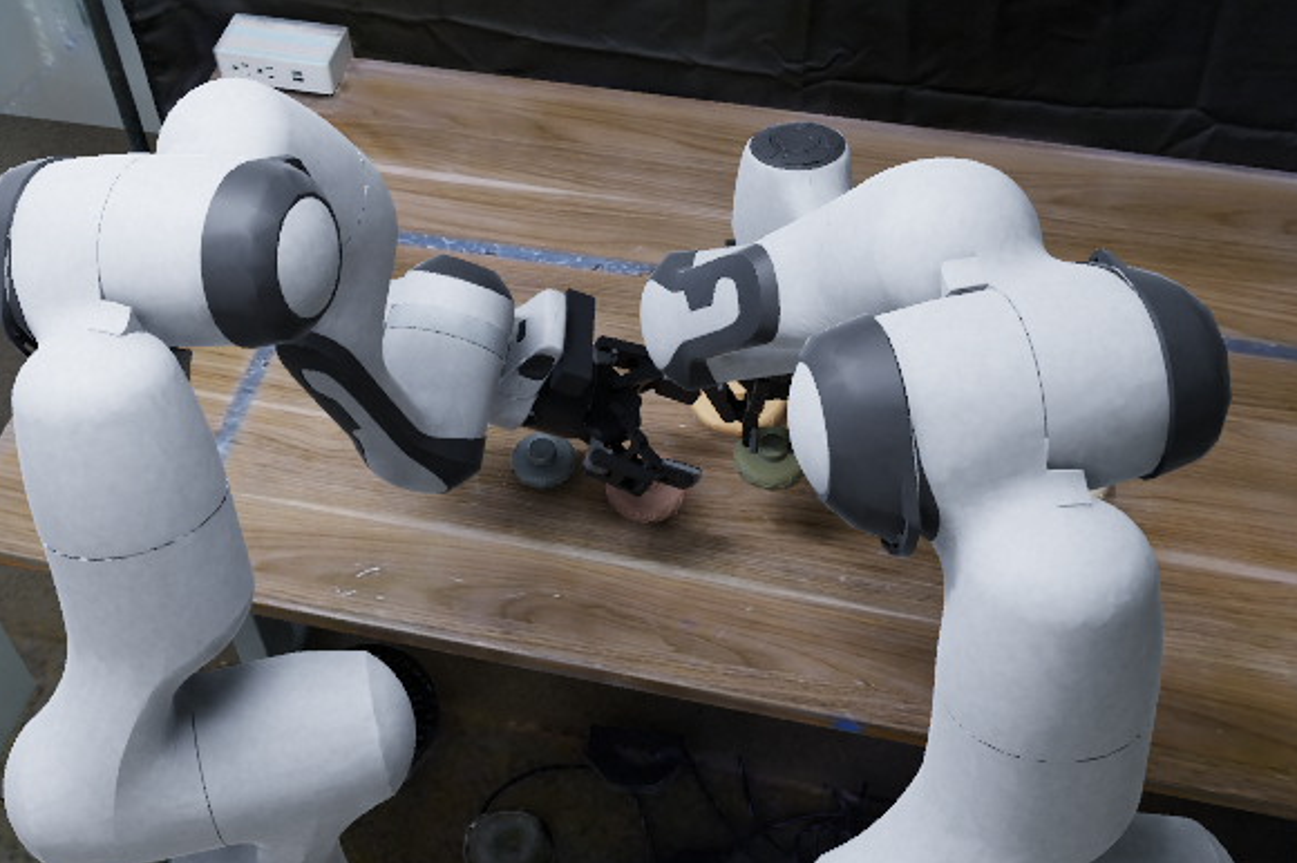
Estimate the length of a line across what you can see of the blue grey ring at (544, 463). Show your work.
Actual size: about 6.1 cm
Edge pixels: (512, 453), (574, 470)
Size in pixels = sqrt((574 - 512)^2 + (470 - 453)^2) = 64 px
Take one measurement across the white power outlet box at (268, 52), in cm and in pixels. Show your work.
Actual size: about 14.8 cm
Edge pixels: (217, 46), (348, 62)
Size in pixels = sqrt((348 - 217)^2 + (62 - 46)^2) = 132 px
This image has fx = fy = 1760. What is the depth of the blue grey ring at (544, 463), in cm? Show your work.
Distance = focal length * actual size / size in pixels = 1760 * 6.1 / 64 = 167.8 cm
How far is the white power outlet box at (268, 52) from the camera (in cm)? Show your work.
Distance = focal length * actual size / size in pixels = 1760 * 14.8 / 132 = 197.3 cm
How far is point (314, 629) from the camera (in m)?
2.602
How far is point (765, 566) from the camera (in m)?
1.581
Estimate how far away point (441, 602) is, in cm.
158.0
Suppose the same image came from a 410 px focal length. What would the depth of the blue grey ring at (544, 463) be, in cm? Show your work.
Distance = focal length * actual size / size in pixels = 410 * 6.1 / 64 = 39.1 cm
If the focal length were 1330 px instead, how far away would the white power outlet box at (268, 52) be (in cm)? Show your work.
Distance = focal length * actual size / size in pixels = 1330 * 14.8 / 132 = 149.1 cm
